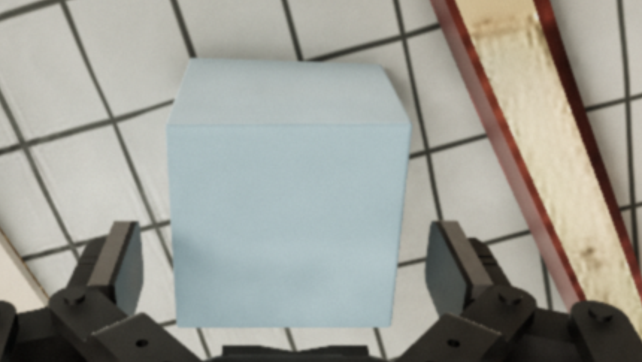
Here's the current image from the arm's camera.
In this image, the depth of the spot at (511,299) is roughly 0.158 meters.
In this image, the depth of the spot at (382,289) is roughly 0.214 meters.
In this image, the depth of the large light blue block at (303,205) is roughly 0.200 meters.
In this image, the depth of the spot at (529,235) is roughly 0.291 meters.
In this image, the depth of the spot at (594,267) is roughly 0.267 meters.
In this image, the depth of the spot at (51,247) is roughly 0.278 meters.
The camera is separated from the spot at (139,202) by 0.271 meters.
